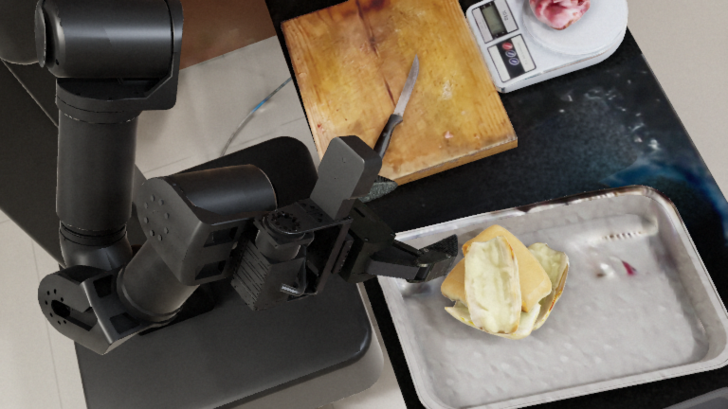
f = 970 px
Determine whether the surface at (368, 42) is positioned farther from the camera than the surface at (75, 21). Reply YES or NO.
YES.
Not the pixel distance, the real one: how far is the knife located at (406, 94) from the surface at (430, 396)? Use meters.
0.46
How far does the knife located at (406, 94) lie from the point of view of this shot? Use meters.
1.45
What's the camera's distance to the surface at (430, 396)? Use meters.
1.23
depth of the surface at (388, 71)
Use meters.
1.47
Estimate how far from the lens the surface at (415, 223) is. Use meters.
1.38
